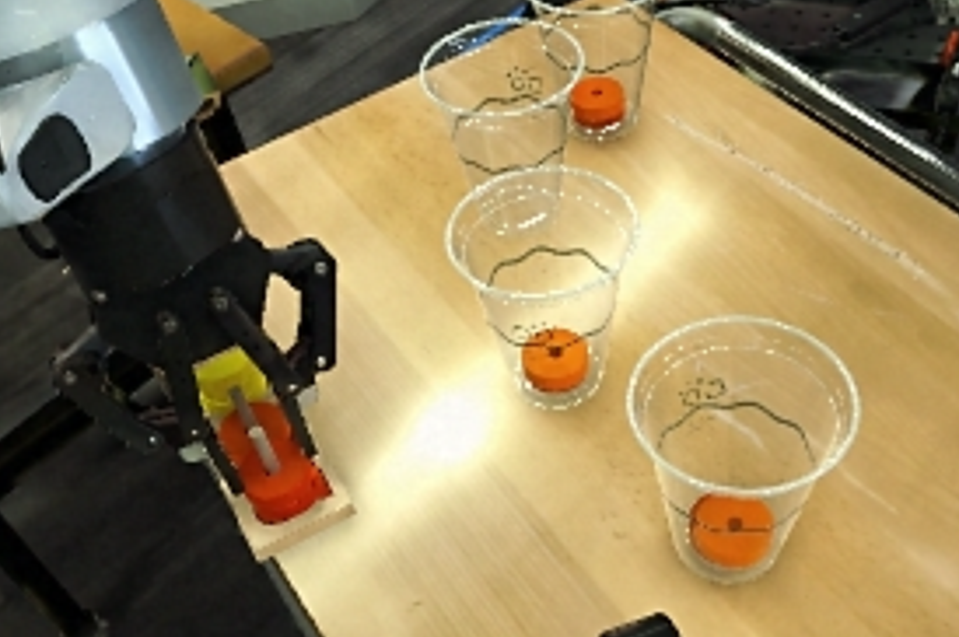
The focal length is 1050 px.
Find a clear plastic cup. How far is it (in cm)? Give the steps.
Position in the image: (778, 407)
Edges: (711, 319), (789, 531)
Apparent span = sqrt((789 - 711)**2 + (531 - 319)**2) = 226 px
Actual span ~ 9.8 cm
Distance = focal length * actual span / apparent span = 1050 * 9.8 / 226 = 45.5 cm
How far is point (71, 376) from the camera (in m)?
0.455
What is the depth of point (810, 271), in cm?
62.2
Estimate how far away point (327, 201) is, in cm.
70.3
